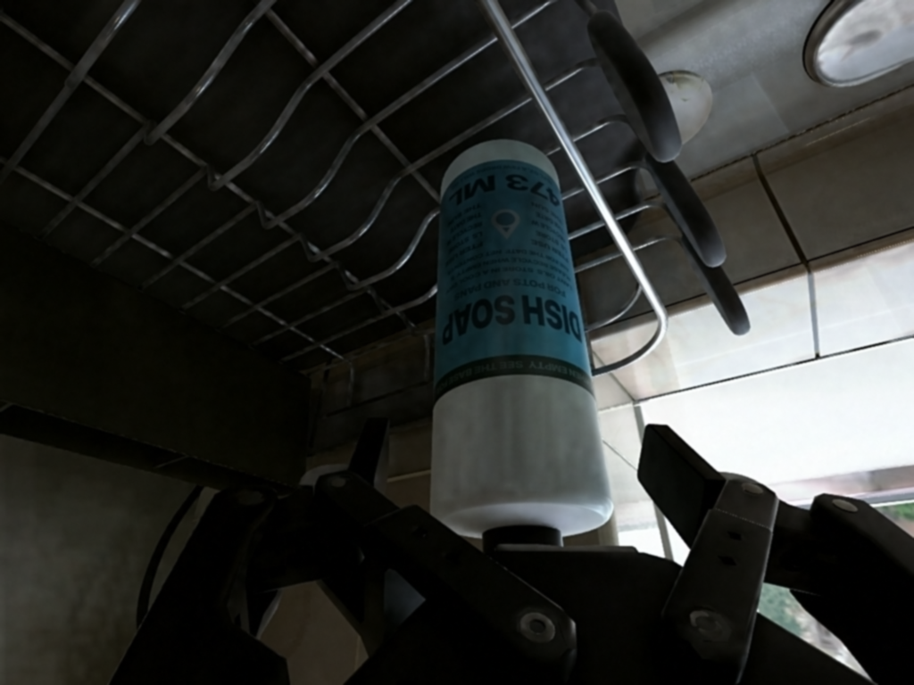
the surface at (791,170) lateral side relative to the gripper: right
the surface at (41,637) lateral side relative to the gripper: left
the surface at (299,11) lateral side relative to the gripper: left
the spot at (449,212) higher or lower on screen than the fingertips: higher
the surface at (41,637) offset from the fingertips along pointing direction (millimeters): 134
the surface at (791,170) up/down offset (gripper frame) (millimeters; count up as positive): 99
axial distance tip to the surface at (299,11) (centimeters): 8.9
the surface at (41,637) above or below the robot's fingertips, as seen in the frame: below
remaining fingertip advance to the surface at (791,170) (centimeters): 14.6
